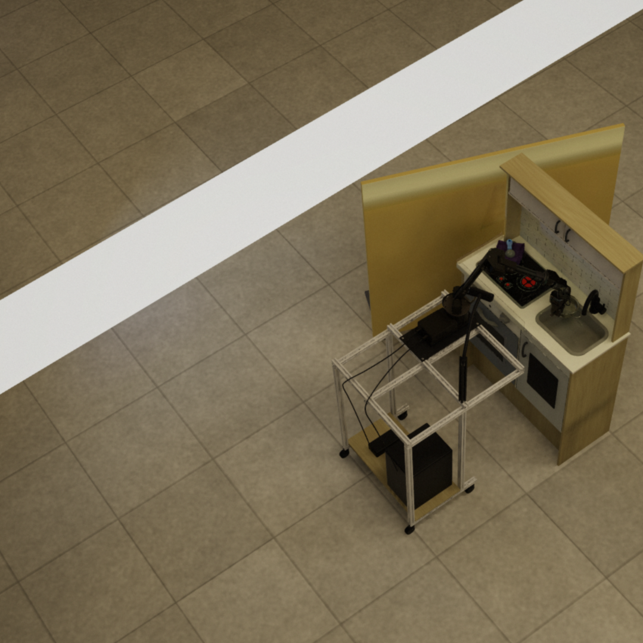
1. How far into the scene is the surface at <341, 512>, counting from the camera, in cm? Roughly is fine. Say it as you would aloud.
Four hundred ninety-one centimetres.
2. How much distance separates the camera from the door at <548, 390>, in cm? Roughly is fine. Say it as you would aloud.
Four hundred sixty-six centimetres.
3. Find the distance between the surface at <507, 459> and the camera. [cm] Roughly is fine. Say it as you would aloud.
Four hundred ninety-nine centimetres.
